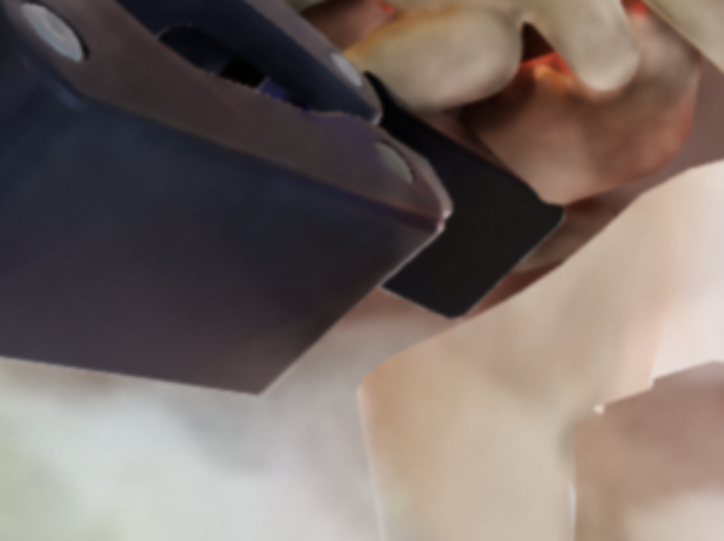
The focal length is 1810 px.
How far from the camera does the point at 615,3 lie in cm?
19.7

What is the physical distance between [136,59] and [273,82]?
0.05 metres

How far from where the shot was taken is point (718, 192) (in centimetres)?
13.5

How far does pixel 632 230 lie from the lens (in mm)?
144

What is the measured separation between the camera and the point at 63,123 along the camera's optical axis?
5.09 inches

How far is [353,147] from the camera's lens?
0.545ft

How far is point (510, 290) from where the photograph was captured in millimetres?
260

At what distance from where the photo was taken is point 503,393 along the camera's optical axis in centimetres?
16.2

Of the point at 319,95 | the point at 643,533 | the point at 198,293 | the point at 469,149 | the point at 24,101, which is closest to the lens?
the point at 24,101

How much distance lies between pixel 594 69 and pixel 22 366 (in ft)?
0.34

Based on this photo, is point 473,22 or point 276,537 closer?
point 473,22

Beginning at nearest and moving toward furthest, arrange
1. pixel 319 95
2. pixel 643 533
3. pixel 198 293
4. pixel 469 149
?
pixel 198 293 < pixel 319 95 < pixel 469 149 < pixel 643 533

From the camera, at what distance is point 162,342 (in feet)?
0.53

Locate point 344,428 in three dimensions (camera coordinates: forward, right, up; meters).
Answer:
(0.256, -0.002, -0.022)

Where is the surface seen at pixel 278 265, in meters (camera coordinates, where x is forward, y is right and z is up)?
(0.160, -0.007, 0.000)

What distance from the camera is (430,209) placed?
171 mm

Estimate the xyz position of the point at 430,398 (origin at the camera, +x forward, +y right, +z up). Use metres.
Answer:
(0.179, 0.007, -0.013)

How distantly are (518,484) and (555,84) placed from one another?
0.07m

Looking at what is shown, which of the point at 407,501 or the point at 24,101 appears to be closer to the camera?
the point at 24,101

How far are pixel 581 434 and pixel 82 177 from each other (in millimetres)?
133

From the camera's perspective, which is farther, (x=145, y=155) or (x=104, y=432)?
(x=104, y=432)

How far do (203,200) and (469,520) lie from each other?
3.9 cm

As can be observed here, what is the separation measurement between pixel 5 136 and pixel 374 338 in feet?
0.44
